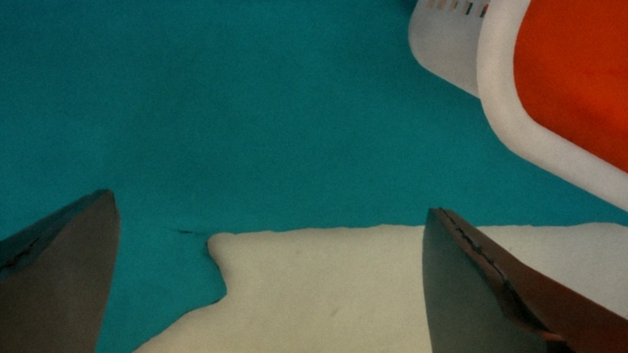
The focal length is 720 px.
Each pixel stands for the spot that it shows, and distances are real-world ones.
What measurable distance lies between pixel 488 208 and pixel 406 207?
2.65 inches

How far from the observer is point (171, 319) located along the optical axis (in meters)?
0.403

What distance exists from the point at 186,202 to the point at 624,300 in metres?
0.424

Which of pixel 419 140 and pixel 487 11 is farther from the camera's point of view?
pixel 419 140

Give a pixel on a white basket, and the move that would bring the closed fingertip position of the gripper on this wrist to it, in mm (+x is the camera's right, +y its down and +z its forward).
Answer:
[464,57], offset (68, -51, 143)

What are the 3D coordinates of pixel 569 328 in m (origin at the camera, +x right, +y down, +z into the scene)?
(0.030, 0.018, 0.085)

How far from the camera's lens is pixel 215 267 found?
40.4cm

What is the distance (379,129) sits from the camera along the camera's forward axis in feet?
1.410

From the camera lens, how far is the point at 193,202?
37.8cm

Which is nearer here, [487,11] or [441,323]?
[441,323]

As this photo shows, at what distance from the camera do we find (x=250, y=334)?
0.447 m

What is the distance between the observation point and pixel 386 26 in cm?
40.9

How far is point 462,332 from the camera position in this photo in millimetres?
116

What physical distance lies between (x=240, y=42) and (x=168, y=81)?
4.4 cm

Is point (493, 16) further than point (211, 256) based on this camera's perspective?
No

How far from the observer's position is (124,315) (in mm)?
392

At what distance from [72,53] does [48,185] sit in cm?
6.4

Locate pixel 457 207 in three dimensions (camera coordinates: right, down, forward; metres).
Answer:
(0.093, 0.020, 0.466)
